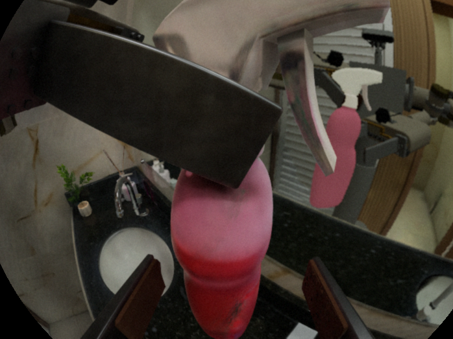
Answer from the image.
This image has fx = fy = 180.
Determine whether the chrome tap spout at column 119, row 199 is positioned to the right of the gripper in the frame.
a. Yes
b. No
b
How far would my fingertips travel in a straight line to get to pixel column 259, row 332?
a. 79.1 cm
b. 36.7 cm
b
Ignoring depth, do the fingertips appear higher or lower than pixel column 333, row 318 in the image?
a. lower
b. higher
b
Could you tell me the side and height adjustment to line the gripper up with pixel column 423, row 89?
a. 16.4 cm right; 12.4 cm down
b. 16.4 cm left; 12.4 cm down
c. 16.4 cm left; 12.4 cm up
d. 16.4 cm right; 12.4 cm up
d
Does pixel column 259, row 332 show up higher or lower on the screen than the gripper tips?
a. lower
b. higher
a
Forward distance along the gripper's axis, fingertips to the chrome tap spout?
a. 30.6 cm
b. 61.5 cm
a
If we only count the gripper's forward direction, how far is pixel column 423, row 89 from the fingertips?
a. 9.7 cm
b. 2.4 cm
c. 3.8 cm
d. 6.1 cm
b
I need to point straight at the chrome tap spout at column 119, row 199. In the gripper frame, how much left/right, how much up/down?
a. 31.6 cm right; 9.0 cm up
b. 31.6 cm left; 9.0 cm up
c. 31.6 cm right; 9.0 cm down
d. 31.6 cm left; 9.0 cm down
d
